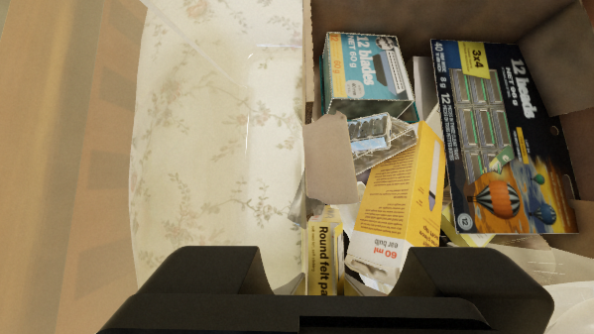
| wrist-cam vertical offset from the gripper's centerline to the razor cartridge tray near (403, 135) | up: 9 cm |
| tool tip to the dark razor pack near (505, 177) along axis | 7 cm |
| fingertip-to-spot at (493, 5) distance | 27 cm |
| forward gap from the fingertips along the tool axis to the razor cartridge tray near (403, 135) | 6 cm |
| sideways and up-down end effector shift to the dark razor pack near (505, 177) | right: 18 cm, then up: 4 cm |
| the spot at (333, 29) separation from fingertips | 23 cm |
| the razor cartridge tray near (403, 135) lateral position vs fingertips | right: 7 cm |
